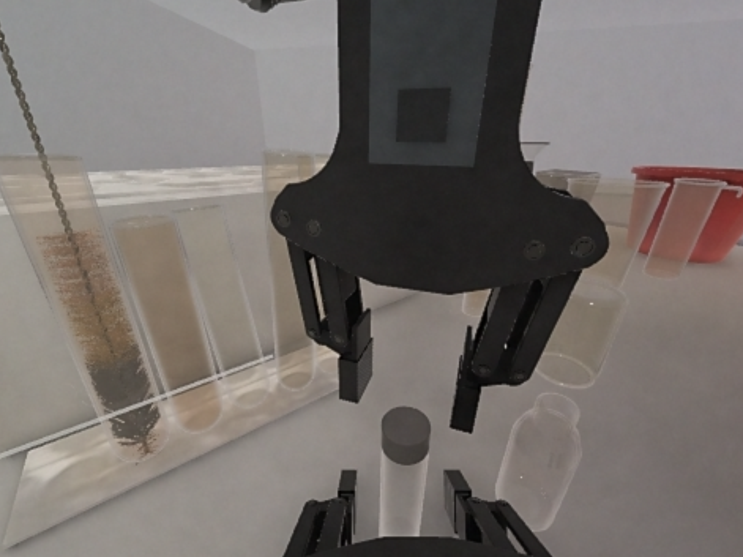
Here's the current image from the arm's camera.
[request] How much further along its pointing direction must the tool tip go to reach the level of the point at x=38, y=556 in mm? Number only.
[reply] 6
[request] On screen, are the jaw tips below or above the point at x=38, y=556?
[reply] above
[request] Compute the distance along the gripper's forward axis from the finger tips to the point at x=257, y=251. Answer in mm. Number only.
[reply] 108
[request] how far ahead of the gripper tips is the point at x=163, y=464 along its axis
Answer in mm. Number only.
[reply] 46
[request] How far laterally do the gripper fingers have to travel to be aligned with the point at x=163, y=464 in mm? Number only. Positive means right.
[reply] -146
